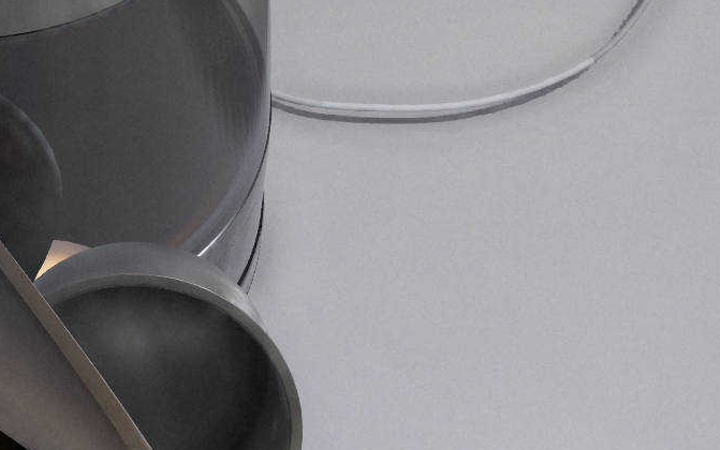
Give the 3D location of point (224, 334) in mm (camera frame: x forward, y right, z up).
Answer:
(291, -27, -22)

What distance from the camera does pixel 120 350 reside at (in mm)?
289

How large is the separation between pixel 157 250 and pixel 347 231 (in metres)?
0.223

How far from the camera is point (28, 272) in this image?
0.259 m

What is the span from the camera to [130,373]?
0.953 ft

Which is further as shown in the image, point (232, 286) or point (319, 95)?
point (319, 95)

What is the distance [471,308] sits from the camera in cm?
48.6

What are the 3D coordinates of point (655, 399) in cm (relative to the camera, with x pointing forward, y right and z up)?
(47.9, 9.8, -5.8)

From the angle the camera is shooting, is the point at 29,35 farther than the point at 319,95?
No

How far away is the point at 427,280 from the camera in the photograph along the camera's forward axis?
1.604ft

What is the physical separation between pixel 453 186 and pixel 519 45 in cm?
6.9

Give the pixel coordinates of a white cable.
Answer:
(435, 106)

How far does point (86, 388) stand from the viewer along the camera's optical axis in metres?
0.137

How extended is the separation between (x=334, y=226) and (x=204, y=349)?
0.206 metres

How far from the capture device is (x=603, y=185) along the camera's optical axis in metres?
0.517

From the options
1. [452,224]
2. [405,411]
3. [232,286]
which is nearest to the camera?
[232,286]

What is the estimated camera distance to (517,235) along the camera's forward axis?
1.647 ft

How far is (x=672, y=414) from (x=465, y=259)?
8.6cm
